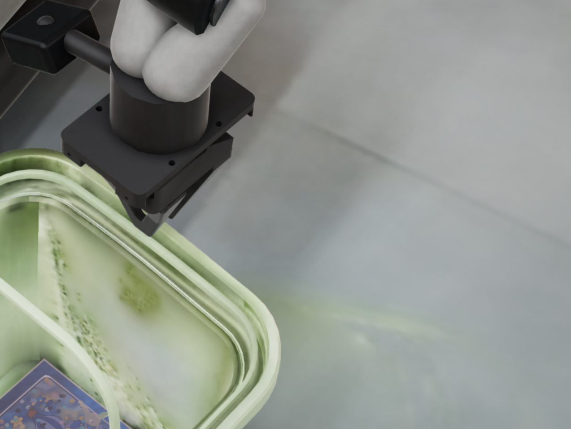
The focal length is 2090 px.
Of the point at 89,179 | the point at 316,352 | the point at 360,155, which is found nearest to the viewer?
the point at 89,179

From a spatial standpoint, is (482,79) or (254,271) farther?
(482,79)

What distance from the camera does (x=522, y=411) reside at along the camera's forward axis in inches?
57.61

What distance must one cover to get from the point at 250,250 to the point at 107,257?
0.22 meters

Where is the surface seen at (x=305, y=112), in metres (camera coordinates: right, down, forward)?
(0.015, -0.079, 1.611)

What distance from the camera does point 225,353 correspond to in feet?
4.22

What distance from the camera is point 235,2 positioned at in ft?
3.68

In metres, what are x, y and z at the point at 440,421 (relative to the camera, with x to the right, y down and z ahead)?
(0.108, 0.144, 1.454)

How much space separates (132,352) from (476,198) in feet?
1.10

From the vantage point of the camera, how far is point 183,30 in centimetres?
113.8

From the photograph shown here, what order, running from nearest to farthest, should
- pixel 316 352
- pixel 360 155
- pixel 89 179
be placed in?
pixel 89 179
pixel 316 352
pixel 360 155

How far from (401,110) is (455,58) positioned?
7.2 cm

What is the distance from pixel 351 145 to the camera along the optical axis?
159.4cm

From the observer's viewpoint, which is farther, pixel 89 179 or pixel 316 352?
pixel 316 352

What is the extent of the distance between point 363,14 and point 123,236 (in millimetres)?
430

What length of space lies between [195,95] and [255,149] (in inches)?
17.00

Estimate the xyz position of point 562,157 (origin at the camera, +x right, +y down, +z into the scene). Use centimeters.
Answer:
(21.2, -4.4, 160.2)

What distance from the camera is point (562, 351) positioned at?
1495 mm

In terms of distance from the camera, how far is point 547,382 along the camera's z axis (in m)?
1.48

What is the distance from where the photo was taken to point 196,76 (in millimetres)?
1142

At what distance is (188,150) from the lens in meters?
1.19

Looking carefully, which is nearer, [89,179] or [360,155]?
[89,179]

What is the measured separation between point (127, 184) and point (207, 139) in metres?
0.06
